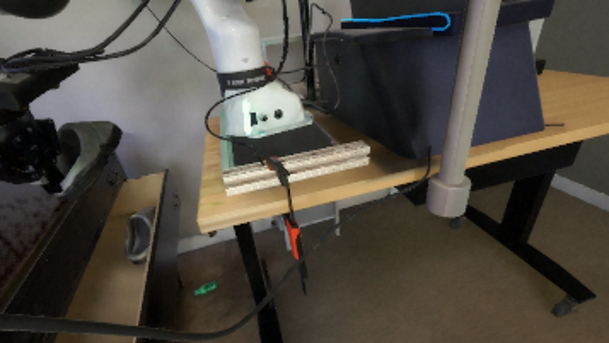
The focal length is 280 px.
[request] How far back from the lens is the grey slipper at pixel (x=81, y=173)?
(1) 449 millimeters
(2) 661 millimeters
[reply] 1
[request] Between the spot at pixel (x=33, y=229) and the spot at pixel (x=157, y=226), which is nearer the lens?
(1) the spot at pixel (x=157, y=226)
(2) the spot at pixel (x=33, y=229)
[reply] 2
[request] Which is the closer of the two, the dark dresser at pixel (x=75, y=239) or the spot at pixel (x=2, y=326)?
(1) the dark dresser at pixel (x=75, y=239)
(2) the spot at pixel (x=2, y=326)
[reply] 2
